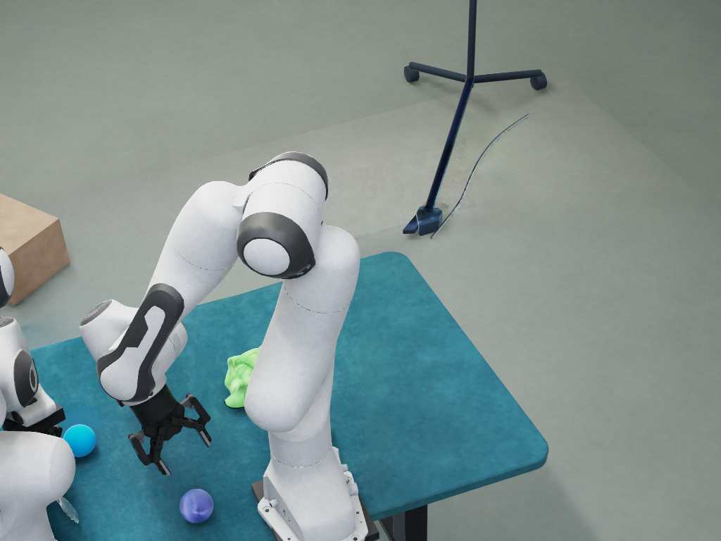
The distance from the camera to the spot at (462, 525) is 2.9m.
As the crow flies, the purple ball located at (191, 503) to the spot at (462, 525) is 1.1m.
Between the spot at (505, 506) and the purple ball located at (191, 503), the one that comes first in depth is the purple ball located at (191, 503).
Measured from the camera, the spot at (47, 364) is 2.4m away.
